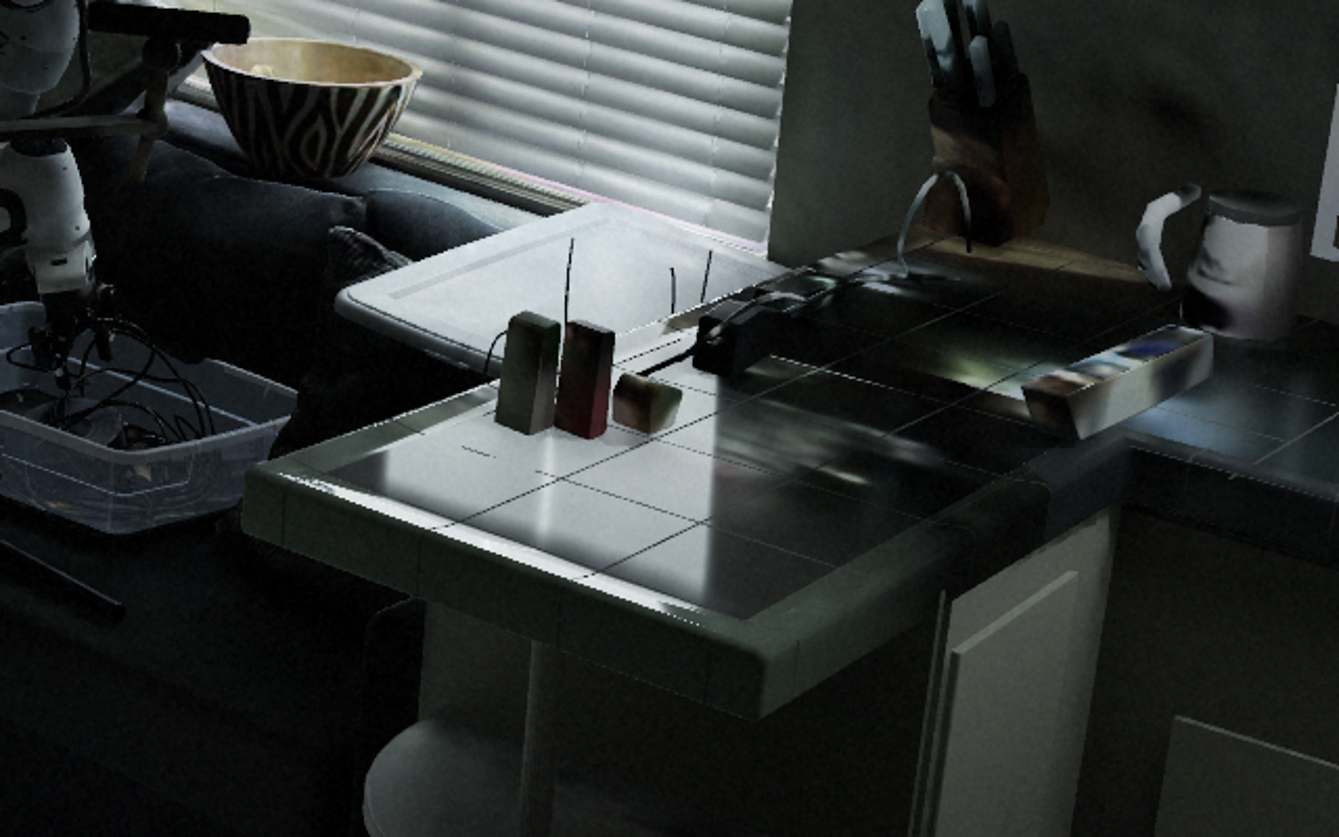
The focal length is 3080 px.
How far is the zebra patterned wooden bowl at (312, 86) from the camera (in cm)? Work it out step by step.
True size ≈ 25.8 cm
Edges: (220, 107), (405, 107)
Apparent size = 405 - 220 = 185 px
Depth = focal length · true size / apparent size = 3080 · 25.8 / 185 = 429.5 cm
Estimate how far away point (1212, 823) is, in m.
3.180
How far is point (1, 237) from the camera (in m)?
3.911
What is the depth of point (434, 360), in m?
3.811
